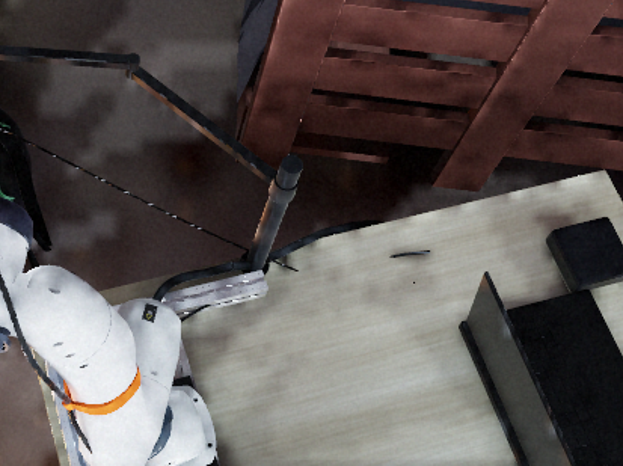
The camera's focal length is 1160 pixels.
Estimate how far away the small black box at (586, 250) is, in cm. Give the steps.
Physical span ≈ 12.4 cm
Endpoints: (580, 223), (596, 287)
Span in pixels = √((596 − 580)² + (287 − 223)²) = 66 px
Distance = focal length × physical span / span in pixels = 1160 × 12.4 / 66 = 217.9 cm
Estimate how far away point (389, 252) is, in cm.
218.9
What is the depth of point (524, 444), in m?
1.97
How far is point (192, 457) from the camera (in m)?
1.93
